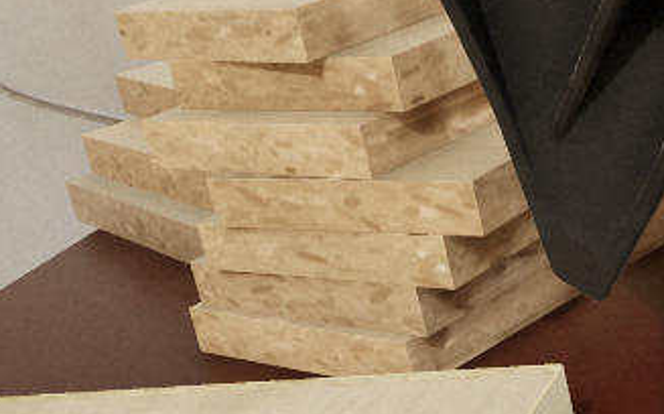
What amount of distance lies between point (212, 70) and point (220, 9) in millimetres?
26

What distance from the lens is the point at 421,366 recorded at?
491 millimetres

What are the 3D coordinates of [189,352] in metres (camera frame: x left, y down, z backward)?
(0.050, 0.051, -0.578)

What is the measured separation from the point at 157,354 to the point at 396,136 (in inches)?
6.01

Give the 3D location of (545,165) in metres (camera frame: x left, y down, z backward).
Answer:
(-0.042, -0.008, -0.323)

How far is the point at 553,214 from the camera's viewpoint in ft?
1.073

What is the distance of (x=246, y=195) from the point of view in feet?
1.686

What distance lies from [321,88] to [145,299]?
189 mm

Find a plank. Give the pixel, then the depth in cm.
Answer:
(299, 155), 49.3 cm

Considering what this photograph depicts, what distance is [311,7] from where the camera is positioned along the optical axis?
0.480 m

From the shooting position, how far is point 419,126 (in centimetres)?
48.3

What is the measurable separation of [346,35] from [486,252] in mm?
77

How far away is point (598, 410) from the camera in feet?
1.470

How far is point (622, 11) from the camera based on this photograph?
29.6 centimetres

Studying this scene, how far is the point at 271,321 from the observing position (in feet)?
1.754
